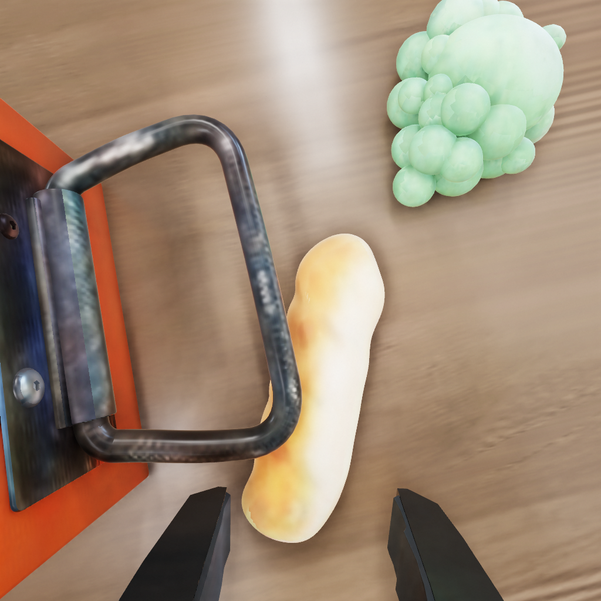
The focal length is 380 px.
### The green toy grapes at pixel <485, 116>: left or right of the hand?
right

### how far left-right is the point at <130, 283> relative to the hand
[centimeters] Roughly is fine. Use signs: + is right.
-7

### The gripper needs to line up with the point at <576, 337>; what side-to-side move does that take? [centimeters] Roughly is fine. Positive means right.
+10

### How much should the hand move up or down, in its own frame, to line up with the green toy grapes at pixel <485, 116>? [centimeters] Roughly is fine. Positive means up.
+12

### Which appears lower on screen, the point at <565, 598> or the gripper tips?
the point at <565, 598>

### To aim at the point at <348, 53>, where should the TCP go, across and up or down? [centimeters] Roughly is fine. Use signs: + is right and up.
+2, +15

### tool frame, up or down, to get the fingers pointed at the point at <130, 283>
up

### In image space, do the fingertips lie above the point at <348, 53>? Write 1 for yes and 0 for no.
0

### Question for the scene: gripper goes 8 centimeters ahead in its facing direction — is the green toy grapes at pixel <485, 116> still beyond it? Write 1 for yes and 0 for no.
0

